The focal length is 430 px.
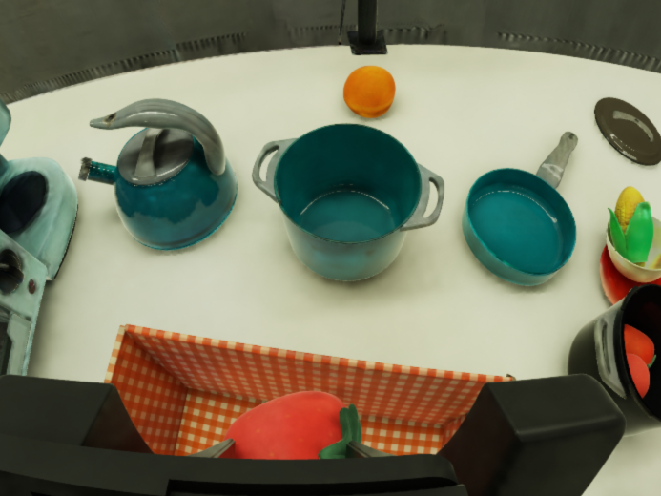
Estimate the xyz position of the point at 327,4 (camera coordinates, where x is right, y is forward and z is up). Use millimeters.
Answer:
(4, 899, 566)

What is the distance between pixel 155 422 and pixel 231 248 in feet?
0.571

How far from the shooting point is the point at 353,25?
973 mm

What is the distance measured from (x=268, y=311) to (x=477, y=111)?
329mm

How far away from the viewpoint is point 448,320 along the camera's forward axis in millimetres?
361

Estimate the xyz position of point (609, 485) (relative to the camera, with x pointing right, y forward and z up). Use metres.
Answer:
(0.254, 0.288, -0.201)

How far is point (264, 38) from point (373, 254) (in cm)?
88.2

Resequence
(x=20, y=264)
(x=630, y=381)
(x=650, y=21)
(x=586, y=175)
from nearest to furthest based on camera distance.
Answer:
(x=630, y=381) < (x=20, y=264) < (x=586, y=175) < (x=650, y=21)

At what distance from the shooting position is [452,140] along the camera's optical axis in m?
0.451

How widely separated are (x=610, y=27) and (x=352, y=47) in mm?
1039

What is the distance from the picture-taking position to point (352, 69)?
1.656ft

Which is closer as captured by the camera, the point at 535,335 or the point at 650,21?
the point at 535,335

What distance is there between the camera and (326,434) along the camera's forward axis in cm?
13.4

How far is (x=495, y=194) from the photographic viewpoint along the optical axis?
1.368 feet

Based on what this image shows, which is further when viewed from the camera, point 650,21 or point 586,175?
point 650,21

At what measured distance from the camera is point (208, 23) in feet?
2.954

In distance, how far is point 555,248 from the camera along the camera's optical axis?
38.9 centimetres
